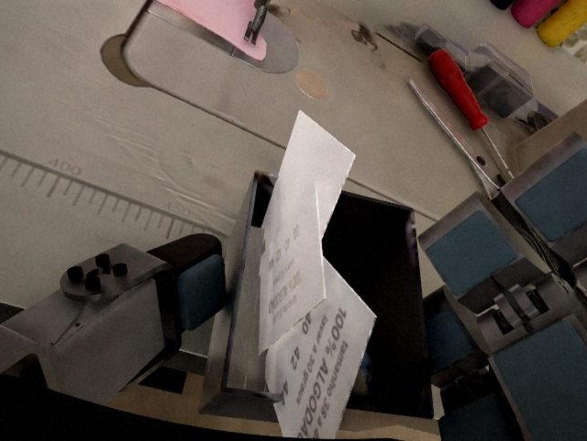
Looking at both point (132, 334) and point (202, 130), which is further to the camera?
point (202, 130)

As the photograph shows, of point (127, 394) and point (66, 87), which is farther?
point (127, 394)

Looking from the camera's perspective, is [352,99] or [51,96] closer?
[51,96]

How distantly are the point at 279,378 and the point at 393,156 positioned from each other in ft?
0.721

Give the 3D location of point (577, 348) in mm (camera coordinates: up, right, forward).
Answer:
(-32, 70, 102)

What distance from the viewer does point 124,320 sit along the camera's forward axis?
4.35 inches

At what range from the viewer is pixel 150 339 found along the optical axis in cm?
12.3

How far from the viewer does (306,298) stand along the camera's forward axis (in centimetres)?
10.2

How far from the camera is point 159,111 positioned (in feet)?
0.723

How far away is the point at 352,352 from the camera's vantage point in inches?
3.22

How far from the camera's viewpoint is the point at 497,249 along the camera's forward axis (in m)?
0.122

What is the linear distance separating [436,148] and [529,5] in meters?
0.379

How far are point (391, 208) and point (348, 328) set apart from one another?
8.5 cm

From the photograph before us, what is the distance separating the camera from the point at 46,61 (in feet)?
0.662

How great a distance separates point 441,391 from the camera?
153 mm

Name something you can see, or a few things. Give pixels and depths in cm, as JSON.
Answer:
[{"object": "red handled screwdriver", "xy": [465, 105], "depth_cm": 36.6}, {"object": "yellow thread spool", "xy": [581, 12], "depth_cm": 55.0}]

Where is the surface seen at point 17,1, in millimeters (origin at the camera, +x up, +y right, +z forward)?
(111, -140, 209)

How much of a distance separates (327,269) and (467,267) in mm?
53
